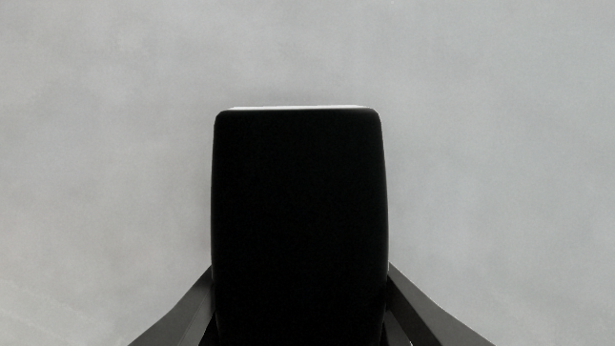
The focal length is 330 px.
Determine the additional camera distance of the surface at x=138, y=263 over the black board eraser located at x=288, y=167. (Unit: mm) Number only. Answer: 86
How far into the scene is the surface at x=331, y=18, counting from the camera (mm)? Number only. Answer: 154
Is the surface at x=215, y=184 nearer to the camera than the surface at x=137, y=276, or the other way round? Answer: surface at x=215, y=184
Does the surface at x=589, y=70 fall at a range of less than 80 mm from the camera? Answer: no
